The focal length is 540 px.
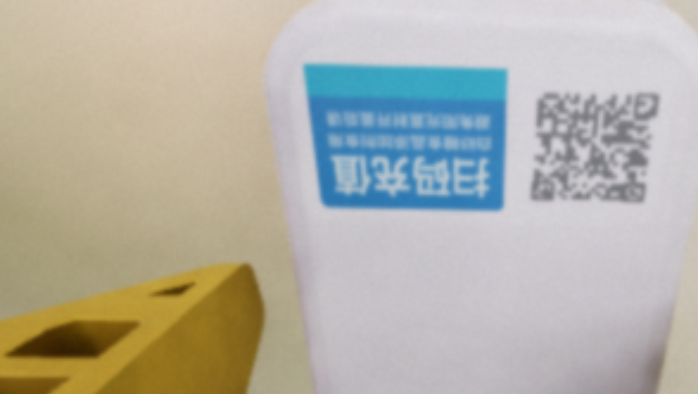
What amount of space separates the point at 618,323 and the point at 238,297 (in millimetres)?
61

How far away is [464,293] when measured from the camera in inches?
3.17

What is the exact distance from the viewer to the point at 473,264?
0.255 ft

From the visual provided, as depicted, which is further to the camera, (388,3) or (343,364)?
(343,364)

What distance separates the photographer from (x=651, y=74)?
59 mm

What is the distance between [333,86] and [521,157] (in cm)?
2.5

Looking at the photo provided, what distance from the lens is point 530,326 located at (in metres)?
0.080

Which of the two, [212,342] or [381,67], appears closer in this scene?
[381,67]

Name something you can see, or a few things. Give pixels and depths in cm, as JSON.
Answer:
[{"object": "white rounded slab", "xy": [402, 160], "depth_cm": 7.3}]

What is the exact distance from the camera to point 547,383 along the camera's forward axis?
0.279ft

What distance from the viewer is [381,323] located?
87mm

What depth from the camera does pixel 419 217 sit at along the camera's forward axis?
0.076m

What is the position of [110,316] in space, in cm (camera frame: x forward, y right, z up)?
(8.4, -2.9, -1.5)

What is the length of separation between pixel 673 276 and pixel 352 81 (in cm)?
5.3

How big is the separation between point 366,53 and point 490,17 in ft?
0.051

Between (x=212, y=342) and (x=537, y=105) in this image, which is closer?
(x=537, y=105)

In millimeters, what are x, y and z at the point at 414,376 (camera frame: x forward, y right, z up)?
(90, 12, -29)

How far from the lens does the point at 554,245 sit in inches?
2.87
